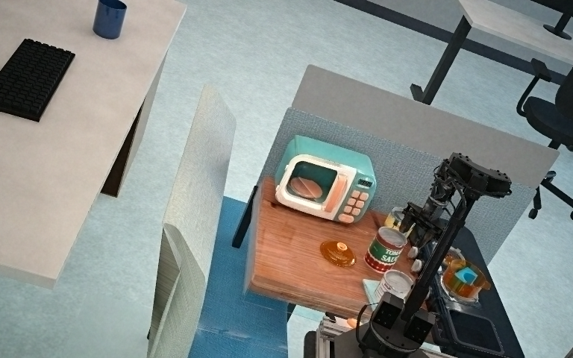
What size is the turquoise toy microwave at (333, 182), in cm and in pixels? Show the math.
Real size ≈ 23.1 cm
Edge pixels: (279, 166), (373, 195)
Apparent size = √((373 − 279)² + (195 − 166)²) = 98 px
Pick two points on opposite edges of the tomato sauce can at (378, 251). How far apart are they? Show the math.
Real size ≈ 6.7 cm
Edge pixels: (369, 247), (396, 261)
Apparent size = √((396 − 369)² + (261 − 247)²) = 30 px
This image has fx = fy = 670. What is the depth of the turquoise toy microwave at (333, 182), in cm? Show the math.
Depth = focal length × real size ÷ apparent size = 670 × 23.1 ÷ 98 = 157.9 cm
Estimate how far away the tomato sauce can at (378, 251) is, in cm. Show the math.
Depth = focal length × real size ÷ apparent size = 670 × 6.7 ÷ 30 = 149.6 cm
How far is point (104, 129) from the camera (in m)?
1.529
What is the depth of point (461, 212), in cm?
107.6
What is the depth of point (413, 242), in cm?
163.3
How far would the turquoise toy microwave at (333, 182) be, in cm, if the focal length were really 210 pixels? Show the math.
Depth = focal length × real size ÷ apparent size = 210 × 23.1 ÷ 98 = 49.5 cm
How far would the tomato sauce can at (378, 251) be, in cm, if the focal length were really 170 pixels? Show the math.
Depth = focal length × real size ÷ apparent size = 170 × 6.7 ÷ 30 = 38.0 cm
